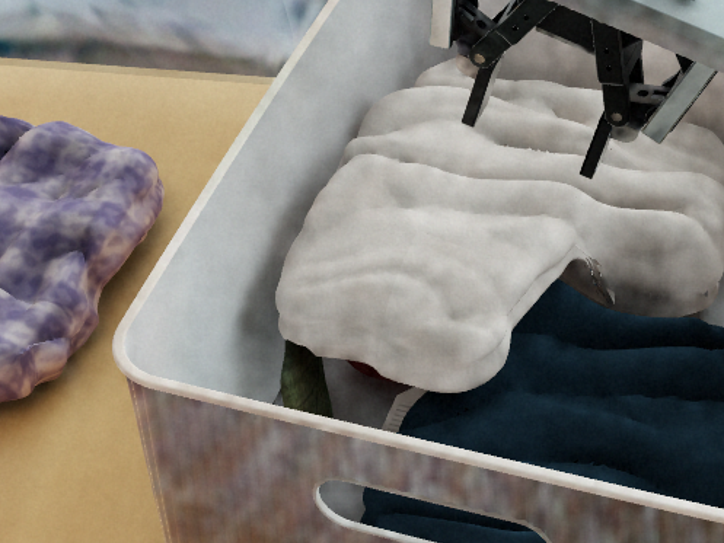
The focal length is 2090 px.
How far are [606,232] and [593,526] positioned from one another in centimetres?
25.3

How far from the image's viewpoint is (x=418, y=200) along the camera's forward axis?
1010mm

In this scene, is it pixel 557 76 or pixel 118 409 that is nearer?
pixel 118 409

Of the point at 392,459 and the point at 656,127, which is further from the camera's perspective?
the point at 656,127

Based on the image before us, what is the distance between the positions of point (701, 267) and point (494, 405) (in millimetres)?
149

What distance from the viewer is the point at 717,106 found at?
1.122 metres

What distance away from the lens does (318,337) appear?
0.965 meters

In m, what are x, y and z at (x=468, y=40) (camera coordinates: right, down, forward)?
(0.050, -0.108, 0.977)

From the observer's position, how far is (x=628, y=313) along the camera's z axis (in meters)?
1.062

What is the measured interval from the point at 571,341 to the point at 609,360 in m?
0.027

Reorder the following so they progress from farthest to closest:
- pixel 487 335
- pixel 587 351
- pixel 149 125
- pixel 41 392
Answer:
pixel 149 125 → pixel 41 392 → pixel 587 351 → pixel 487 335

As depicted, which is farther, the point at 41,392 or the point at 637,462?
the point at 41,392

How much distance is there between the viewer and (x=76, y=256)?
43.27 inches

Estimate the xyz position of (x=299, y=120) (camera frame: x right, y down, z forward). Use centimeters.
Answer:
(-3.1, -7.4, 101.8)

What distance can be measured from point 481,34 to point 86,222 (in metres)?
0.254

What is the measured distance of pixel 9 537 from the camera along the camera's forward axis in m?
1.002

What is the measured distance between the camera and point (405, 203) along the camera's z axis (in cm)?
100.9

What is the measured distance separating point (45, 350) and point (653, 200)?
317mm

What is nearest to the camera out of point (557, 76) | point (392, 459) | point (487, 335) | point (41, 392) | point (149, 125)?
point (392, 459)

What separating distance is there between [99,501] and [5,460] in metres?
0.058

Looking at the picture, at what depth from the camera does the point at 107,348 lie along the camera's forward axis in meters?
1.094

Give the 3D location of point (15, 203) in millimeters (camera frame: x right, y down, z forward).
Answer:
(-187, -37, 1123)

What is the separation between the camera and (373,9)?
1.088 metres
